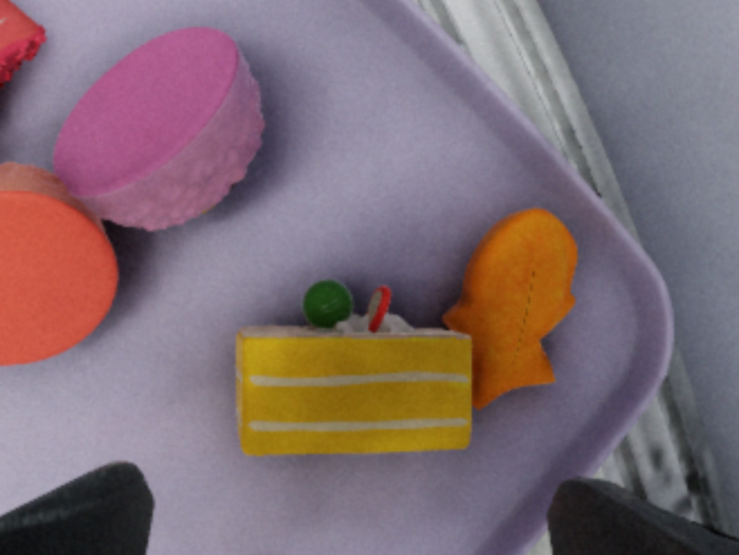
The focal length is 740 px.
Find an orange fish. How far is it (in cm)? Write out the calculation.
Position in the image: (490, 311)
Opposite edges: (482, 408), (535, 207)
Apparent span = sqrt((535 - 482)^2 + (408 - 207)^2) = 208 px
Real span ≈ 6.5 cm
Depth = focal length * real span / apparent span = 740 * 6.5 / 208 = 23.1 cm
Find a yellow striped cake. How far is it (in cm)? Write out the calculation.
Position in the image: (367, 369)
Opposite edges: (236, 368), (471, 363)
Apparent span = sqrt((471 - 236)^2 + (368 - 363)^2) = 235 px
Real span ≈ 6.5 cm
Depth = focal length * real span / apparent span = 740 * 6.5 / 235 = 20.5 cm
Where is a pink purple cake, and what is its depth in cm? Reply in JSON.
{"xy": [178, 144], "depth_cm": 15.6}
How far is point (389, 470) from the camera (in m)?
0.23
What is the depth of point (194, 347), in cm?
21.3
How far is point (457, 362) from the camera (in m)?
0.20
